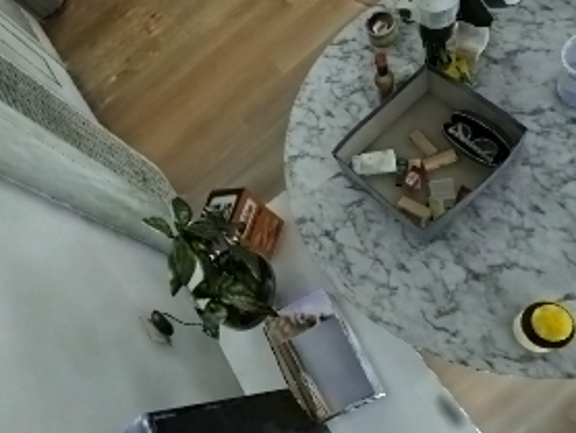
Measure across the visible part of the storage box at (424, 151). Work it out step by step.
True size: about 32.5 cm
Edge pixels: (376, 200), (481, 95)
Size in the image = sqrt((481 - 376)^2 + (200 - 95)^2) = 148 px
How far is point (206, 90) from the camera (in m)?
2.42
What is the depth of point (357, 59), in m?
1.28
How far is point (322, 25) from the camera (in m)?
2.35
